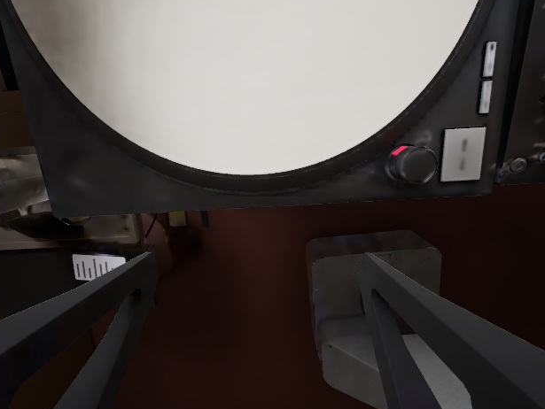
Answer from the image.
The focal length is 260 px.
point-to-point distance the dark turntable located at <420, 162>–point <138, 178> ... 0.206 m
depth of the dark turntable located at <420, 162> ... 0.171 m
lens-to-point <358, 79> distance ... 0.166 m
